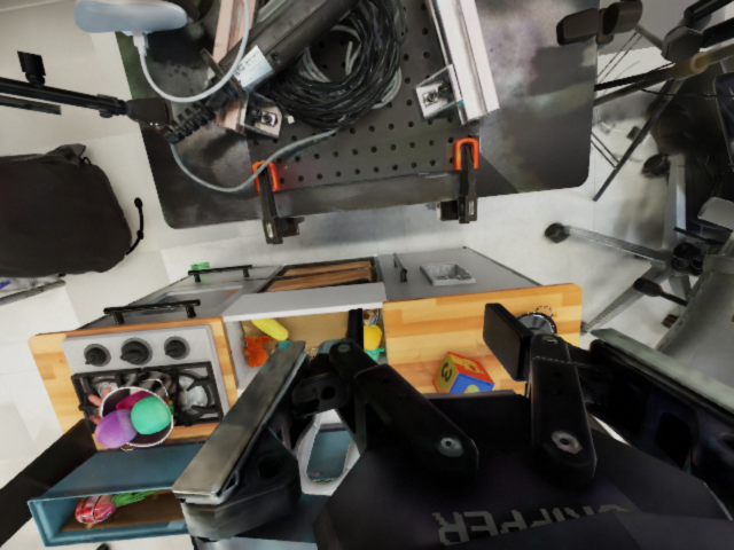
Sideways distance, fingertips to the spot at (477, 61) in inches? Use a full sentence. The off-center distance of the spot at (477, 61) from the gripper centerline is 4.0 inches to the right.
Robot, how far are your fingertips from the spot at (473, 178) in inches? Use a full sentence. The distance from the fingertips to the spot at (473, 178) is 11.4 inches.
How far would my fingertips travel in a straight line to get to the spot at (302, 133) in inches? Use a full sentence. Measured from the fingertips, the spot at (302, 133) is 13.3 inches away.
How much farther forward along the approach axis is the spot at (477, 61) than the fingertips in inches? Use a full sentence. The along-axis distance from the fingertips to the spot at (477, 61) works out to 10.2 inches.
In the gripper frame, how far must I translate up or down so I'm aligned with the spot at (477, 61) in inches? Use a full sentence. On the wrist cam picture, the spot at (477, 61) is away from where the fingers aim, vertically, by 7.6 inches up.
